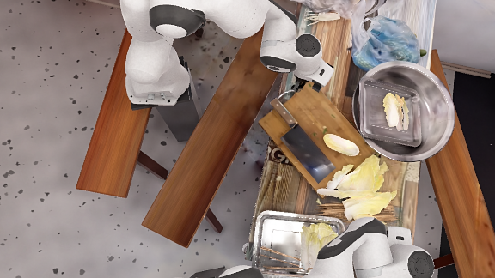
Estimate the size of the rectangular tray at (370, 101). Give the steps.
Real size ≈ 21.3 cm
Edges: (390, 83), (390, 141)
Size in the image = 141 − 83 = 58 px
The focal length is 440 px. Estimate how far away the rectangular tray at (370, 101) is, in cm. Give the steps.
Distance from the camera = focal length × real size ÷ size in the image = 440 × 21.3 ÷ 58 = 161.6 cm
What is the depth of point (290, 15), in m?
1.282
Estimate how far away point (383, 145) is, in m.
1.603
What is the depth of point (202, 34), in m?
2.418
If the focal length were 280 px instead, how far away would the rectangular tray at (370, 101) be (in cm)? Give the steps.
Distance from the camera = focal length × real size ÷ size in the image = 280 × 21.3 ÷ 58 = 102.8 cm
